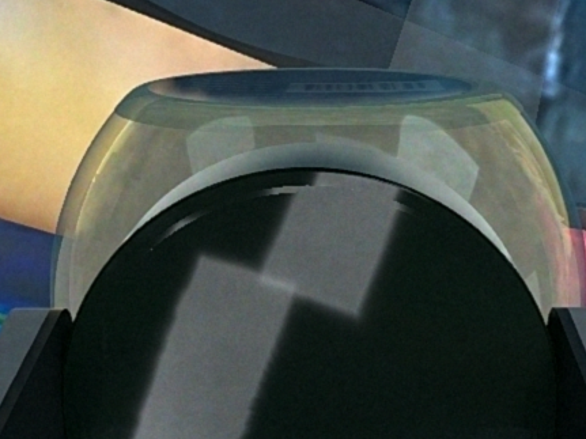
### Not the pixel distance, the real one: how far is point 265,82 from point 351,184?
Around 6.9 cm

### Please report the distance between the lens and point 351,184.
Around 12.0 cm

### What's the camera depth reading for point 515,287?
Around 12.2 cm

